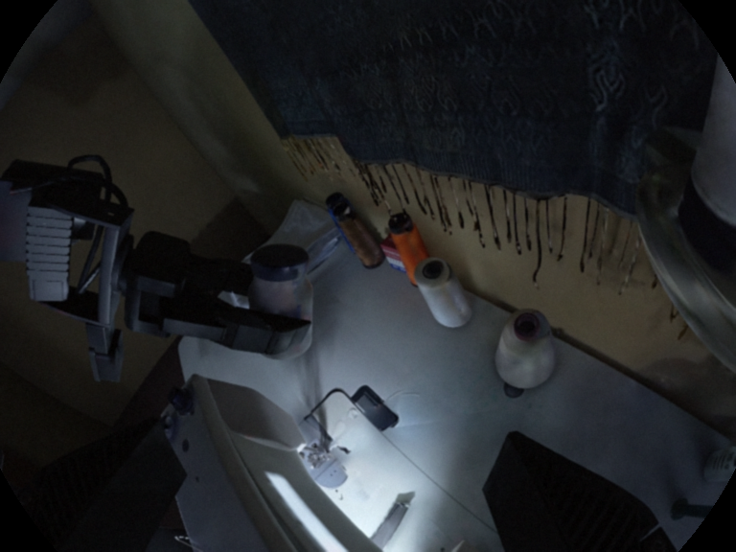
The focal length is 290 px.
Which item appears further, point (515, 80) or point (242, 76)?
point (242, 76)

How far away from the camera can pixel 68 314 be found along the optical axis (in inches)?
5.77

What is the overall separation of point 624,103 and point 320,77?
237 mm

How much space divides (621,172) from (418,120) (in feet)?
0.481

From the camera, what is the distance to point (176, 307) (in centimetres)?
18.1

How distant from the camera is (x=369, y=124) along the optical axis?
0.241 m

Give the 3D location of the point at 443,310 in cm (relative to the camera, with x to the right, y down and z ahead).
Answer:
(9.5, 4.4, 35.3)

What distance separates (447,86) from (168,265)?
237mm

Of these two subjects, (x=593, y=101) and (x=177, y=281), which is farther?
(x=177, y=281)

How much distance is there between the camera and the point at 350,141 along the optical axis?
0.894ft

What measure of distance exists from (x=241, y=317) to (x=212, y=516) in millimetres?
151

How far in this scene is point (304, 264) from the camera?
0.242 meters

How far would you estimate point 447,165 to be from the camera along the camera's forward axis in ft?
0.688

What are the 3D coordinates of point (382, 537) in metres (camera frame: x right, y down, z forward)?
(0.017, 0.306, 0.236)

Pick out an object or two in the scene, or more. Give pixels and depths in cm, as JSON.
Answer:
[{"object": "white thread cone", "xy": [517, 366], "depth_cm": 26.8}, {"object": "brown thread cone", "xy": [360, 238], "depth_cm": 47.1}]

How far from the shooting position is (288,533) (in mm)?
114

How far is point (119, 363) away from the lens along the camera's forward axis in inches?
8.00

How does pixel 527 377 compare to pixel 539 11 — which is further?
pixel 527 377
